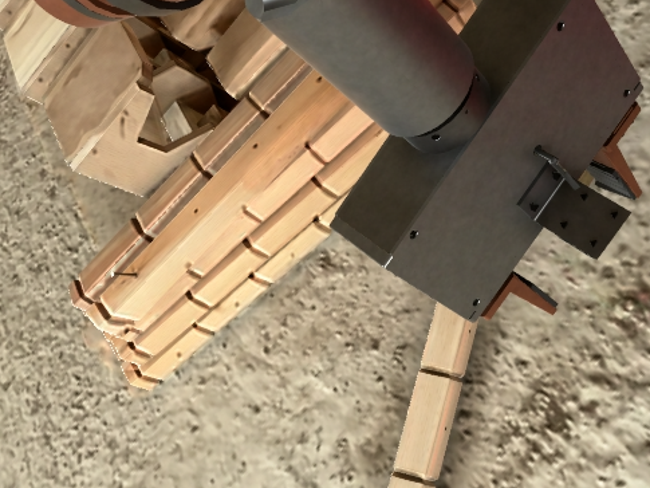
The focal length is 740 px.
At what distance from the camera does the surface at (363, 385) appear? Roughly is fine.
Roughly 0.57 m.
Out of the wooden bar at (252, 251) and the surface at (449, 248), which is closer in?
The surface at (449, 248).
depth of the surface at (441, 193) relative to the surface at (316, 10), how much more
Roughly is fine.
Roughly 0.07 m.
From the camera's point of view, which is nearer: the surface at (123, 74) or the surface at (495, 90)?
The surface at (495, 90).
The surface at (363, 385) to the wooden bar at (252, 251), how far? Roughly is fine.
Roughly 0.14 m.
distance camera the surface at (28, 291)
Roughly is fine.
Roughly 0.81 m.
